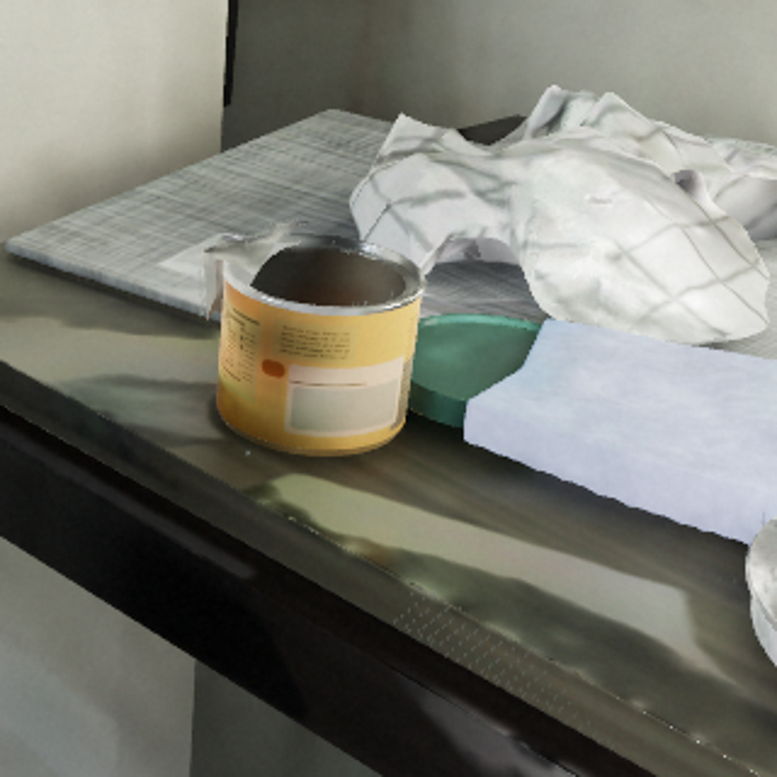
**Question:** Okay, the open tin at (287, 375) versus the towel at (569, 185): which one's closer to the camera?
**Answer:** open tin

**Question:** What's the range from the camera to the pale blue cloth at (724, 416) (inches)? Leave out the unit.
**Answer:** 34.0

**Question:** How about the open tin at (287, 375), does it exceed 5 inches across? True or false?
**Answer:** false

